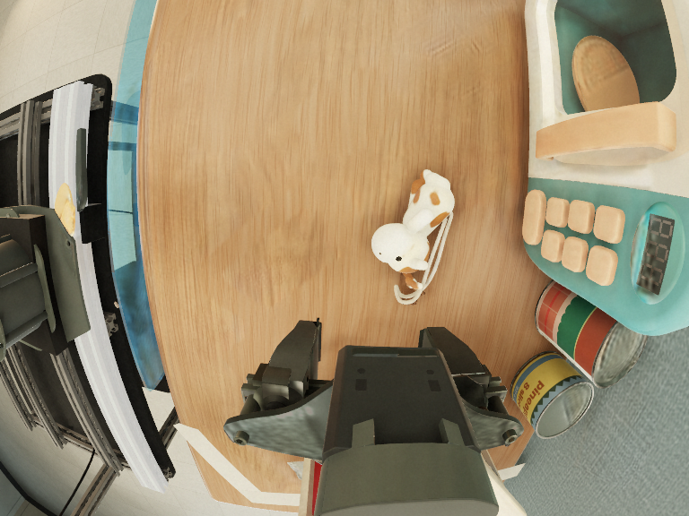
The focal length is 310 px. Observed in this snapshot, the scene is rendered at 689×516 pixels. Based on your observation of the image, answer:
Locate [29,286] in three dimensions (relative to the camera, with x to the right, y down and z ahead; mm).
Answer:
(-267, 24, 162)

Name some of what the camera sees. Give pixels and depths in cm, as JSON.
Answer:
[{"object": "tin can", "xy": [541, 381], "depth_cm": 20.5}, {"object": "white brown toy", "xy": [413, 246], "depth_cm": 17.5}]

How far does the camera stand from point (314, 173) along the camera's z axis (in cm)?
19.0

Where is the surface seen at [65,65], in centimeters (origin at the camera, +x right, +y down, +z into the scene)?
(-108.7, -74.8, 66.7)

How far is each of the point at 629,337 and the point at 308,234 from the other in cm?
24.1

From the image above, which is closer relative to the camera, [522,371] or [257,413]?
[257,413]

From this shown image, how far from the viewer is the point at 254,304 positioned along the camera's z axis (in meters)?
0.213

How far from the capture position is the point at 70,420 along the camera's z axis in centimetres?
30.2

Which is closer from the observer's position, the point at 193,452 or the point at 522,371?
the point at 522,371

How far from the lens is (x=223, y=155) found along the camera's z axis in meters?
0.185

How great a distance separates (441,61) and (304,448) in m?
0.225

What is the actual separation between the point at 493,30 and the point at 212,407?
0.387 meters

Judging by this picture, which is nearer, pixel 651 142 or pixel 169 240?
pixel 651 142

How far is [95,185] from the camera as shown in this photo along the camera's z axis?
0.216m

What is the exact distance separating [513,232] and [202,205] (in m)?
0.223

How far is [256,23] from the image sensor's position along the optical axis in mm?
161

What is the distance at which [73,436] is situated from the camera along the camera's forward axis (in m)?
0.302

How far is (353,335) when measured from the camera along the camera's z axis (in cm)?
22.1
